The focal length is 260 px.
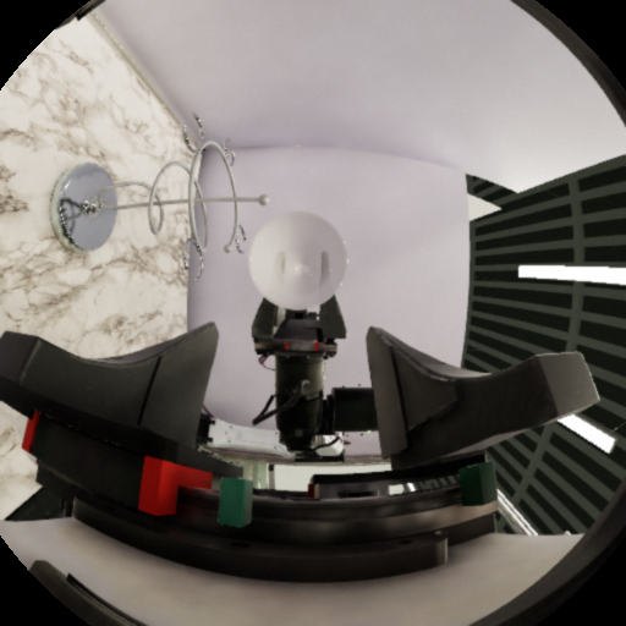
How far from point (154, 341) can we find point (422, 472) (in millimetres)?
647

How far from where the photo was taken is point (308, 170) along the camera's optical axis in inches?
29.88

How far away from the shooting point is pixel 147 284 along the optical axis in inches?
20.41

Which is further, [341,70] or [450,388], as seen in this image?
[341,70]

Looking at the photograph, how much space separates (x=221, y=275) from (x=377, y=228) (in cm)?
50.9

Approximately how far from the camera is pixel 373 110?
52.2cm

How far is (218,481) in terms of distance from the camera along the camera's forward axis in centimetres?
4.7

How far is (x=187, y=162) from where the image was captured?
61.8 centimetres

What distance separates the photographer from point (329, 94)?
474 mm

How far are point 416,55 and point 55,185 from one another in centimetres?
64.3

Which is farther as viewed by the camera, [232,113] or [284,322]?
[232,113]

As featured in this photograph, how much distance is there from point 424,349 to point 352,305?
291 mm

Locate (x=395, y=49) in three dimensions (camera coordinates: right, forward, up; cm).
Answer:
(15.4, 29.9, 49.0)

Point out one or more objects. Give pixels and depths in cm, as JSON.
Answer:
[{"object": "silver wine glass rack", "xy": [84, 184], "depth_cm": 25.8}, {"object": "clear wine glass", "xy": [314, 263], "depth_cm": 24.1}]

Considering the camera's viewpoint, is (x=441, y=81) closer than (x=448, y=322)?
Yes

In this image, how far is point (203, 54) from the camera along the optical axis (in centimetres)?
31.0

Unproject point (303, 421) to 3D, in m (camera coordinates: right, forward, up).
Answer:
(-0.010, 0.282, -0.122)

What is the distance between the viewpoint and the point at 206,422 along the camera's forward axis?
1.633ft
